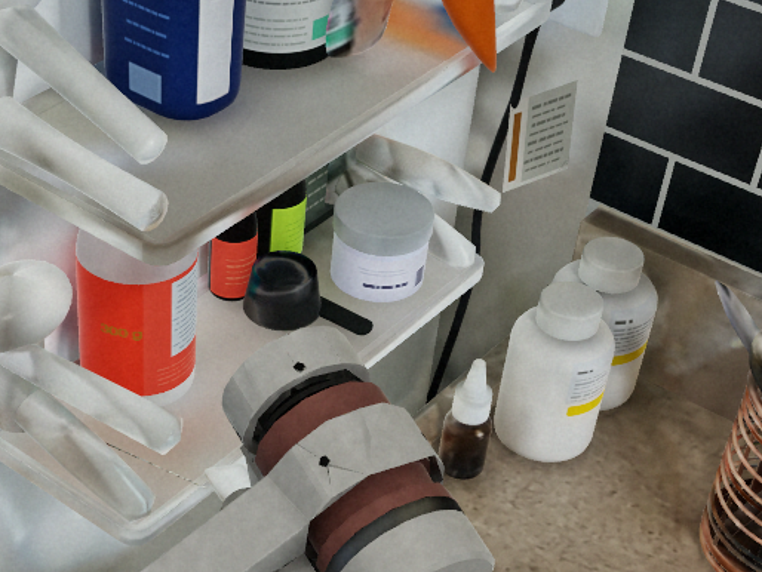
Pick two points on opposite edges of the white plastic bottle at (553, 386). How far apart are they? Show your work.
True size ≈ 6.5 cm
Endpoints: (502, 376), (602, 397)
Size in the image = √((602 − 502)² + (397 − 376)²) = 102 px
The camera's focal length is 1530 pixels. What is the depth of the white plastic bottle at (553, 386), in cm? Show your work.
Depth = focal length × true size ÷ size in the image = 1530 × 6.5 ÷ 102 = 97.5 cm
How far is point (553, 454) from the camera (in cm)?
100.3
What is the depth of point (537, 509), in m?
0.983
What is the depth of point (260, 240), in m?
0.855
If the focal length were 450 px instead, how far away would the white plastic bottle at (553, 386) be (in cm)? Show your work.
Depth = focal length × true size ÷ size in the image = 450 × 6.5 ÷ 102 = 28.7 cm
